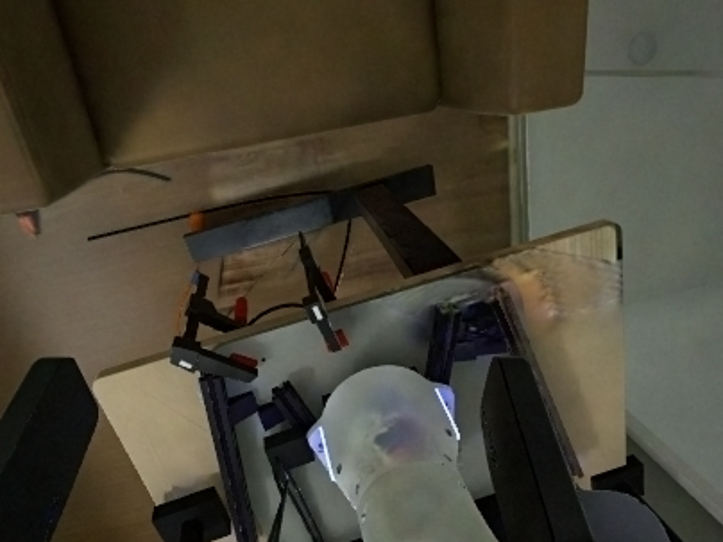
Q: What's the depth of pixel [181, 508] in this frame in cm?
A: 64.3 cm
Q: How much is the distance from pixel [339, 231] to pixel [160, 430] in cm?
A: 82.9 cm
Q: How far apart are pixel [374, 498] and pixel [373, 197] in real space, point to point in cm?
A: 78.8 cm
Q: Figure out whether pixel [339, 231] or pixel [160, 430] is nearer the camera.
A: Pixel [160, 430]
